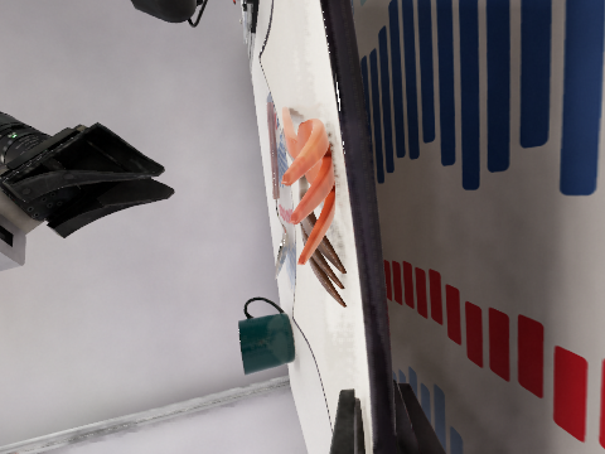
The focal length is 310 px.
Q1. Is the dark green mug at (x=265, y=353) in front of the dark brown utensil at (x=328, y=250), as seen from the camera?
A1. No.

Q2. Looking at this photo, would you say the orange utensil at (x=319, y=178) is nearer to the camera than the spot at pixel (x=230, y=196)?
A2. Yes.

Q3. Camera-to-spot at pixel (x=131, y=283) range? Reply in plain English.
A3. Roughly 28.9 in from the viewpoint.

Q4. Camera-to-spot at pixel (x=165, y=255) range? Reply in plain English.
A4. Approximately 29.2 in.

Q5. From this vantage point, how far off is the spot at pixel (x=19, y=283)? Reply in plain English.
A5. About 27.4 in from the camera.

